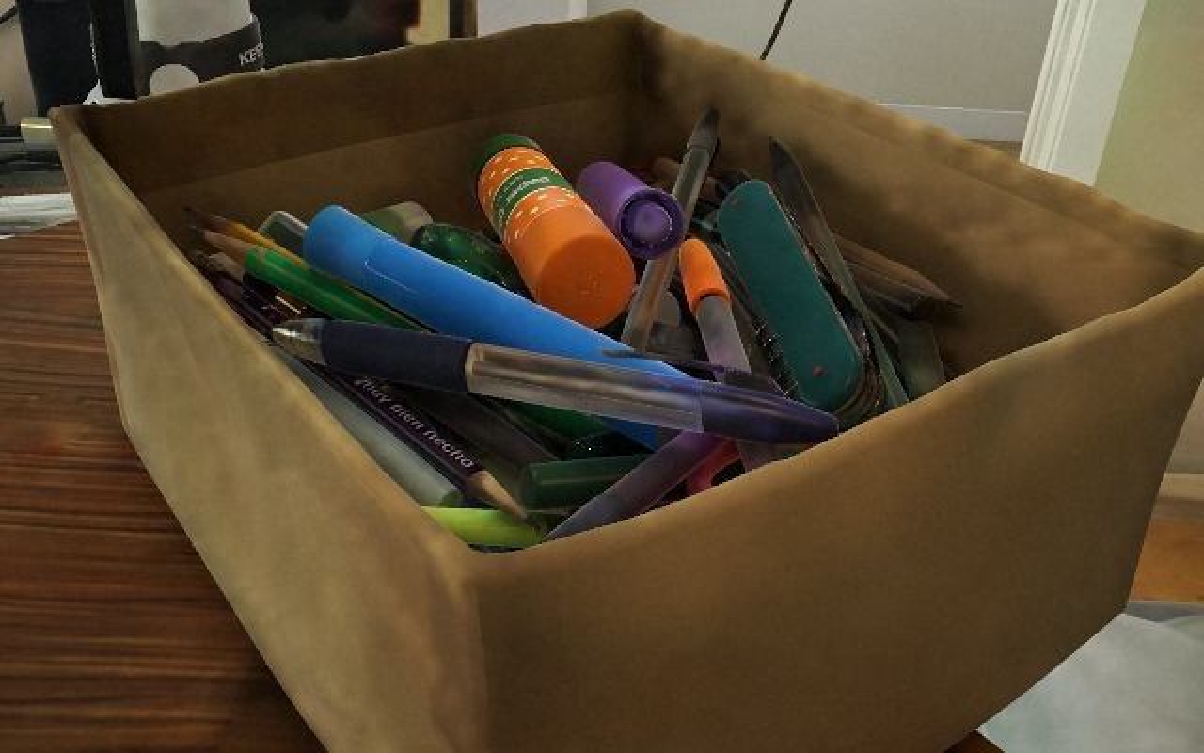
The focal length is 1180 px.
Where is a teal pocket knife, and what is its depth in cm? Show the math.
Location: (830, 336)
Endpoints: (762, 324), (840, 284)
Size in the image = √((840 - 762)² + (324 - 284)²) = 88 px
True size ≈ 2.3 cm
Depth = focal length · true size / size in the image = 1180 · 2.3 / 88 = 30.8 cm
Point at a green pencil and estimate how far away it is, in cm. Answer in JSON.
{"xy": [343, 305], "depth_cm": 30.7}
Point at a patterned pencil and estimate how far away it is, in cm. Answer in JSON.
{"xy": [448, 458], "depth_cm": 26.8}
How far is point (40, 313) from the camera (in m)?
0.438
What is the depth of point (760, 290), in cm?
31.4
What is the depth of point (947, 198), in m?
0.329
